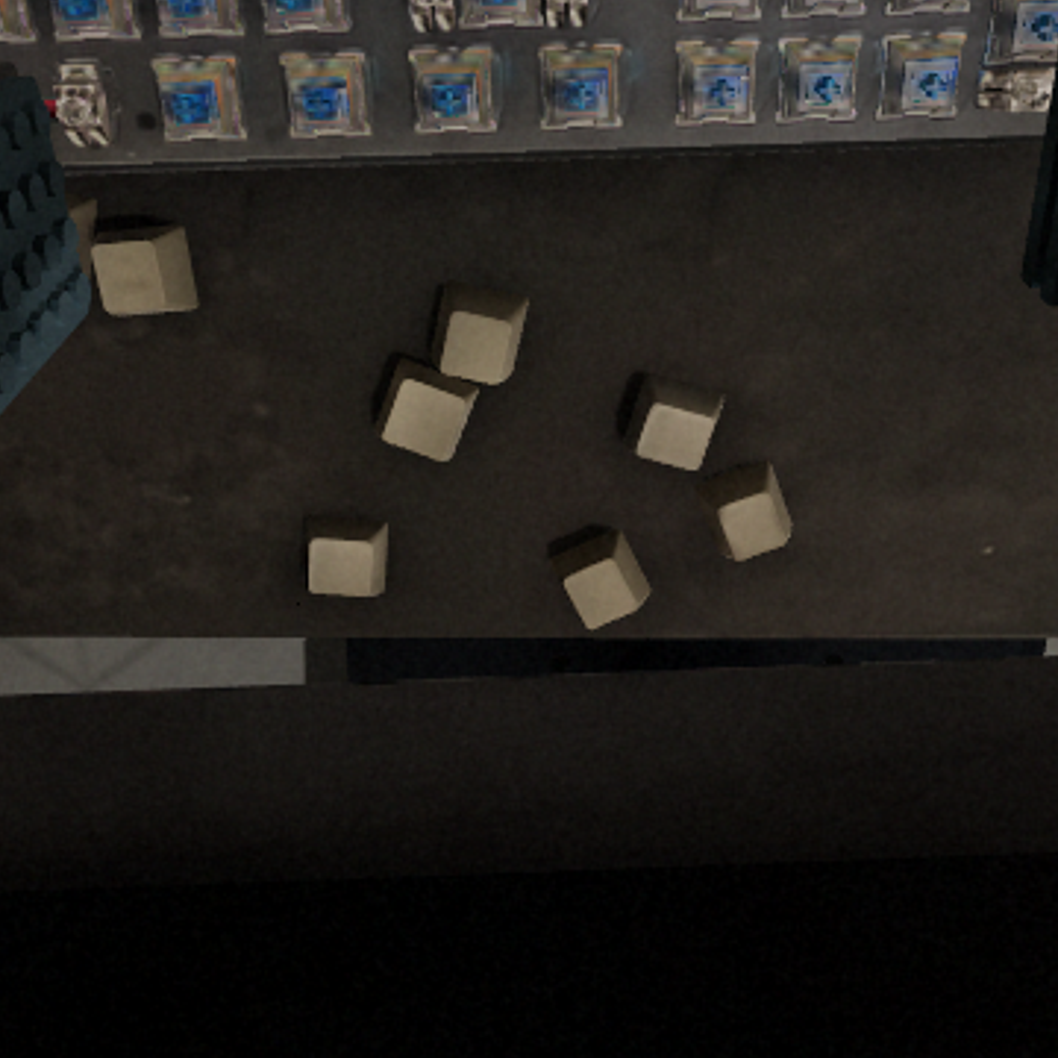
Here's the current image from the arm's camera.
**the small keycap at (756, 521), width
I need it in m. Answer in a sentence.**
The small keycap at (756, 521) is roughly 0.018 m across.

